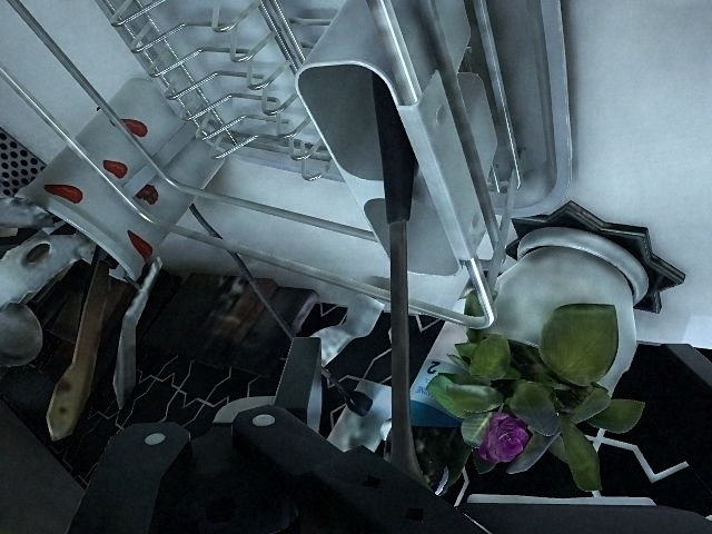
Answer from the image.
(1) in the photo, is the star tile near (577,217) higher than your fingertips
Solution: Yes.
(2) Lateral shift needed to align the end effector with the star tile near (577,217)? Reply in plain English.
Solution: Should be 12.6 cm right.
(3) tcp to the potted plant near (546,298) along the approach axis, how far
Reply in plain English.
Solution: The potted plant near (546,298) is 24.9 cm ahead.
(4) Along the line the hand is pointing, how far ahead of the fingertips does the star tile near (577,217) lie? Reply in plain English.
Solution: Approx. 28.9 cm.
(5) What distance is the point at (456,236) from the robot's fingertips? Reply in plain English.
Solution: That's about 14.8 cm.
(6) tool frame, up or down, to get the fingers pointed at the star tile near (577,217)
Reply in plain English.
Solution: Shift down.
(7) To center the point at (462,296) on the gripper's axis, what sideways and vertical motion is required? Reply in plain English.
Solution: It's 6.4 cm right and 13.8 cm down.
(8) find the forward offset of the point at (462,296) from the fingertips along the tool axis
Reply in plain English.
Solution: 41.0 cm forward.
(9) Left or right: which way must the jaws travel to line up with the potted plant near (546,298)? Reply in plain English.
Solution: Right!
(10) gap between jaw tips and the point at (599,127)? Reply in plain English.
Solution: That's about 26.8 cm.
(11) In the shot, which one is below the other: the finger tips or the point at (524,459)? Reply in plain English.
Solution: In the shot, the point at (524,459) is below the finger tips.
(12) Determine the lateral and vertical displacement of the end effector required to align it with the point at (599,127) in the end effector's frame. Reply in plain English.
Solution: It's 11.5 cm right and 4.1 cm up in the gripper's frame.
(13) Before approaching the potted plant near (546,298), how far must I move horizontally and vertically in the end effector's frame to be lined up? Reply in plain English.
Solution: Go 9.6 cm right and 7.9 cm down.
